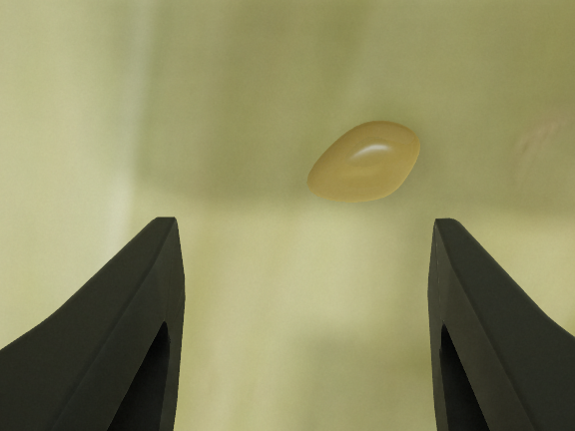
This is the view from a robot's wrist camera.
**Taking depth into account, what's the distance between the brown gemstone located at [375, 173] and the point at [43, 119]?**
Approx. 6.1 cm

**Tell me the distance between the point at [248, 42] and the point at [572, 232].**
Approx. 7.1 cm

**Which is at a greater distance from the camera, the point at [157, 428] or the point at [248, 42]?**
The point at [248, 42]

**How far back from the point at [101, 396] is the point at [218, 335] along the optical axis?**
Approx. 10.9 cm

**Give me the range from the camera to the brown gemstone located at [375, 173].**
Approx. 16.1 cm

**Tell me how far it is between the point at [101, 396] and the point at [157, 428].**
Approx. 2.8 cm

